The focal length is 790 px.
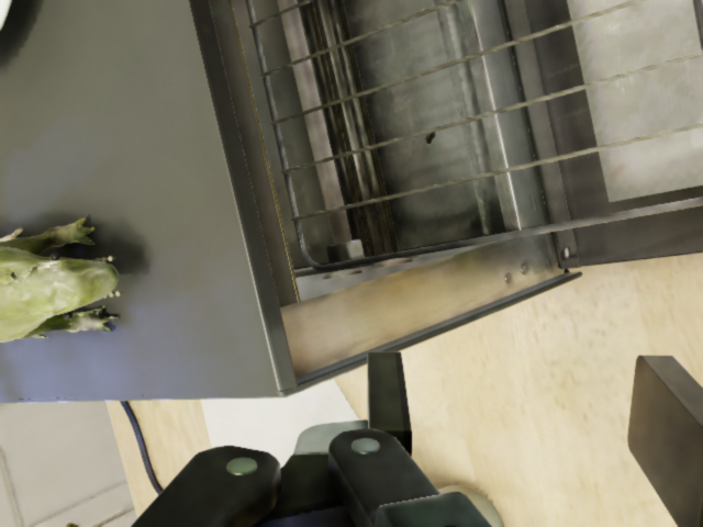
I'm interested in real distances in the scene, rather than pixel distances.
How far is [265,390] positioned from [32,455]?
4.711 ft

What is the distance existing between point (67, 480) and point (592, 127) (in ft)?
4.841

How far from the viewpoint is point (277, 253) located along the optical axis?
0.272m

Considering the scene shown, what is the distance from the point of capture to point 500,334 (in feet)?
1.448

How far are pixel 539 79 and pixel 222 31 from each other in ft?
0.543

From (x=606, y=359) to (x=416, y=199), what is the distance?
128 millimetres

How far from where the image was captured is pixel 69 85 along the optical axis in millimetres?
298

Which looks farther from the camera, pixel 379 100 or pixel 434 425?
pixel 434 425

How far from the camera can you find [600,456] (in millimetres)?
417

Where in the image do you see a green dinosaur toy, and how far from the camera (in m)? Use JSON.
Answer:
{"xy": [46, 281], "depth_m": 0.255}

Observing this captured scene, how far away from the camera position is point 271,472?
0.369 ft

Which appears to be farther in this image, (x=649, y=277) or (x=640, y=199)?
(x=649, y=277)

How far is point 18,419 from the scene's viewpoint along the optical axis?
152.1 cm

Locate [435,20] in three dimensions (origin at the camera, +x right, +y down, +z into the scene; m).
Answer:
(0.042, -0.123, 0.400)

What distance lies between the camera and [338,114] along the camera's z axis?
43.0 centimetres

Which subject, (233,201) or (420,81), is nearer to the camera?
(233,201)

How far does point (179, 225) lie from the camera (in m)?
0.273

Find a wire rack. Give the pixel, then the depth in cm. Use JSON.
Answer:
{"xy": [420, 251], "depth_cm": 35.5}

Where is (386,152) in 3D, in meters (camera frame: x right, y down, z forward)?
(0.019, -0.061, 0.434)
